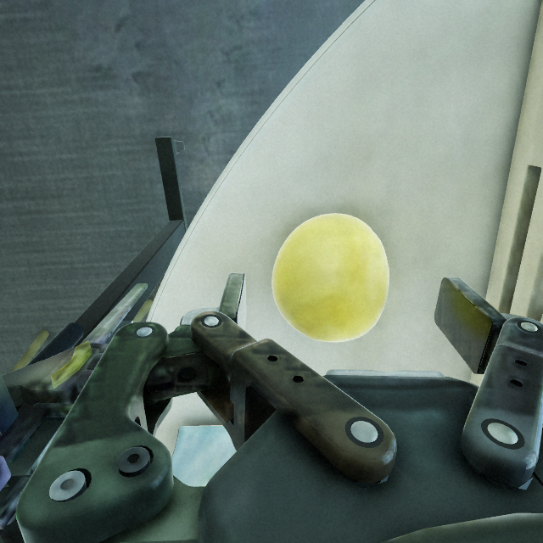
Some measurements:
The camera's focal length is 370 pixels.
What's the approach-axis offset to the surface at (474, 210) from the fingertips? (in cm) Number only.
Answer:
3.4
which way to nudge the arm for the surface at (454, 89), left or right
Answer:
right
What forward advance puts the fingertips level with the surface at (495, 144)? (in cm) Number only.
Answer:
3.4
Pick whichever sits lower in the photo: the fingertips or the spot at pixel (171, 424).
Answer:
the spot at pixel (171, 424)
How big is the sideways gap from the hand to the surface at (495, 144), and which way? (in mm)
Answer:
right: 76
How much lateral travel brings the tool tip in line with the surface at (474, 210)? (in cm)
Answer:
right: 7.3
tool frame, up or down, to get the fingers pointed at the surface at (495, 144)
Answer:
up
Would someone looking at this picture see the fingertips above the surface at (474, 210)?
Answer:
no
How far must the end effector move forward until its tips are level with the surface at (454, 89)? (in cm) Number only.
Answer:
3.3
